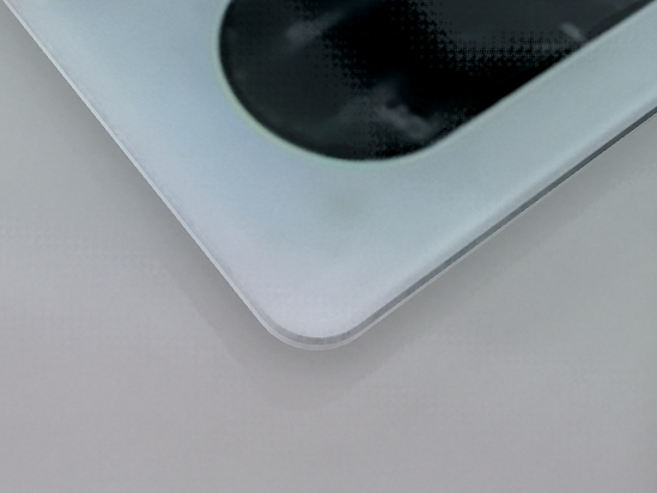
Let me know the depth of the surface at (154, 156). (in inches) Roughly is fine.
5 in
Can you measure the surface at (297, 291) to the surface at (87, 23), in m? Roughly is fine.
0.06 m
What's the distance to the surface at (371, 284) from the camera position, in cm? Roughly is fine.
12 cm
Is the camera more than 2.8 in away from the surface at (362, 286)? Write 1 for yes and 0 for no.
1
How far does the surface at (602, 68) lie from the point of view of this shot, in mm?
146 mm
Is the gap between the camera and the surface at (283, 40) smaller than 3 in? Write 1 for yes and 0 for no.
0
